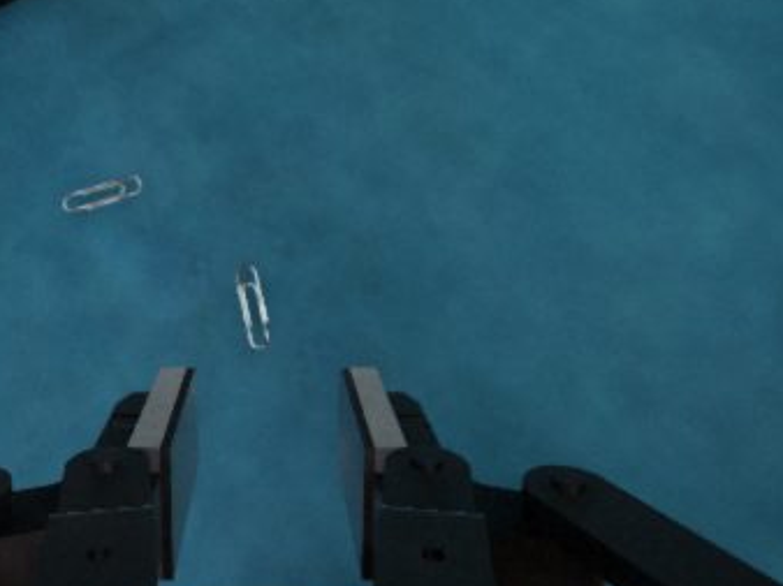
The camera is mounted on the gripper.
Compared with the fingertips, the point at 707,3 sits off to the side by 15.2 centimeters right.
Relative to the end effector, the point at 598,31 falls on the right.
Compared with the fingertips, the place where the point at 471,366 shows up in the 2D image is higher.
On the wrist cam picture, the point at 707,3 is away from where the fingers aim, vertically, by 8.9 centimeters up.
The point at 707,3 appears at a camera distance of 28.6 centimeters.
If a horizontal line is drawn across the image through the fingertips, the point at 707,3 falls above it.
